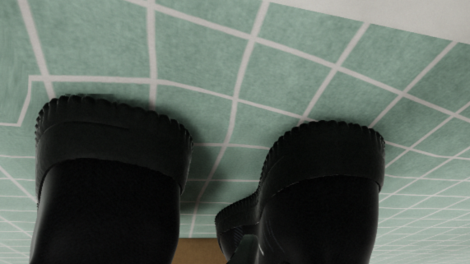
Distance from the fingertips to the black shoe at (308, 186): 64 mm.
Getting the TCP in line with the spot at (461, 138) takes 94 mm right and 24 mm up.
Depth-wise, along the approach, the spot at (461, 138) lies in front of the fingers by 104 mm.
